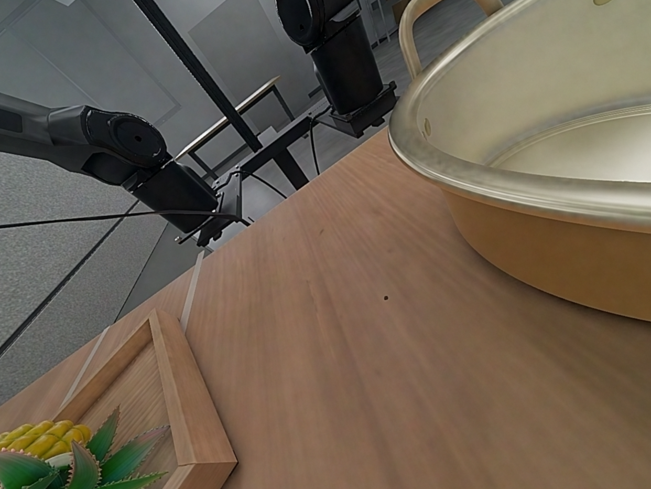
quick q: point (x=553, y=121) farther from cam than point (x=381, y=344)? True or false?
true

quick q: point (x=500, y=456) farther from cam than point (x=46, y=325)? True or false?
false

quick q: point (x=41, y=263) farther from cam than point (x=516, y=162)? True or false?
true

Is the separation between point (x=108, y=476) and the camera under 20 cm? True or false?
true

